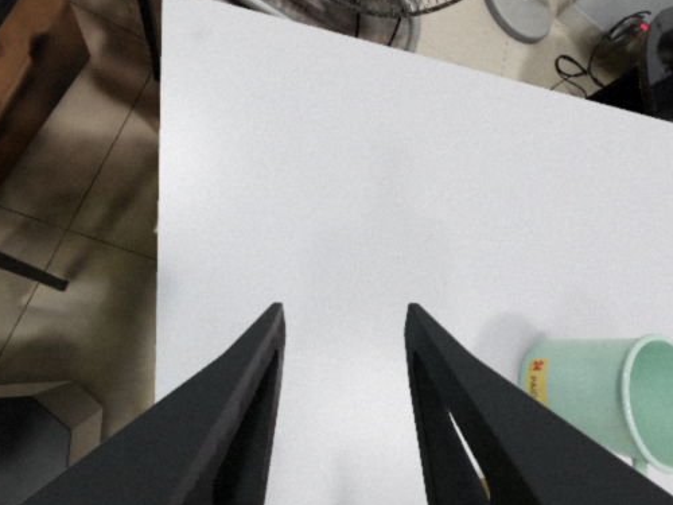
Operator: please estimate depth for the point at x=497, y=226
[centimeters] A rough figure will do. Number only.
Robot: 32
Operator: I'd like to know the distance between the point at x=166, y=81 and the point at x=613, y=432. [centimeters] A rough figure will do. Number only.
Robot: 38
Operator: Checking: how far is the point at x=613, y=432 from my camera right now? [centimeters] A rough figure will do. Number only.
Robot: 22
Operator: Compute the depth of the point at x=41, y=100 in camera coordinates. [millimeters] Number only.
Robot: 821
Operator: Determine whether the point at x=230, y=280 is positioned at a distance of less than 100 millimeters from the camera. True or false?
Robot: False
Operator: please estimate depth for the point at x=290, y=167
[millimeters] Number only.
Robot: 255
